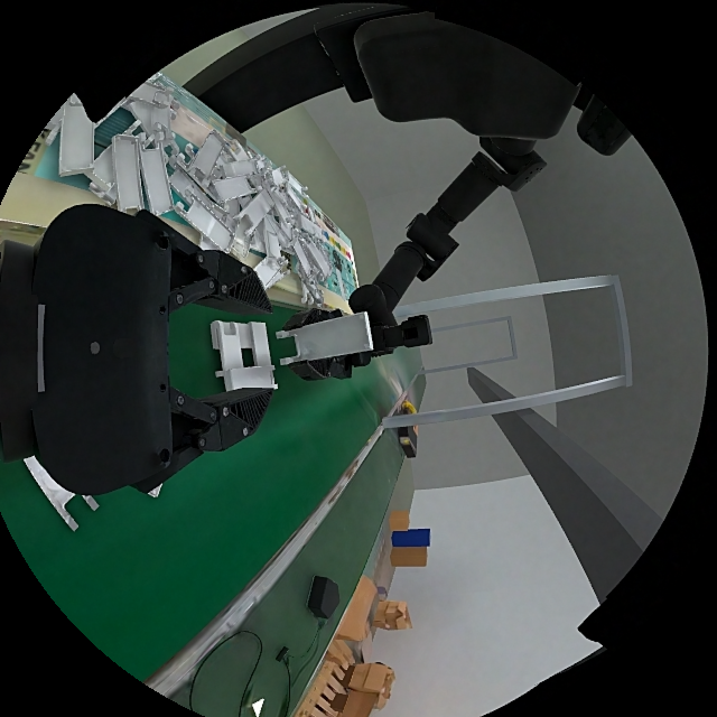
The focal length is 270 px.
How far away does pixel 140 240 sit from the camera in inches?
2.14

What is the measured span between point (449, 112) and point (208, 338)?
0.49 m

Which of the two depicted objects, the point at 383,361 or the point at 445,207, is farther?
the point at 383,361

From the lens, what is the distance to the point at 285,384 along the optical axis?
1.593 feet

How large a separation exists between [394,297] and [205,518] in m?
0.52

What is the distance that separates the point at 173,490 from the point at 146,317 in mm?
265

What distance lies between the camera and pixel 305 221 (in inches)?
21.46

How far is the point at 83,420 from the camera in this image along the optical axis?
0.04 metres

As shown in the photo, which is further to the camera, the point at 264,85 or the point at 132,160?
the point at 264,85

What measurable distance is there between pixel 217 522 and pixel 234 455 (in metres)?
0.10

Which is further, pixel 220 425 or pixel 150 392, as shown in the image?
pixel 220 425

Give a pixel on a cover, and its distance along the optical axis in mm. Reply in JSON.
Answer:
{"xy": [223, 243], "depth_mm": 317}

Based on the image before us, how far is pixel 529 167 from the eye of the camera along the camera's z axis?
0.36m

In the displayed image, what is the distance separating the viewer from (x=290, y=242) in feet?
1.57

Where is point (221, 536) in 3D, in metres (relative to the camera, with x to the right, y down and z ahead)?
(-0.177, 0.229, 0.261)

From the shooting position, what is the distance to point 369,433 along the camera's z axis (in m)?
0.93

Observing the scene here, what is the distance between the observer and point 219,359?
1.099 ft

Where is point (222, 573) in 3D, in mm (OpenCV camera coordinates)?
(-176, 278, 237)
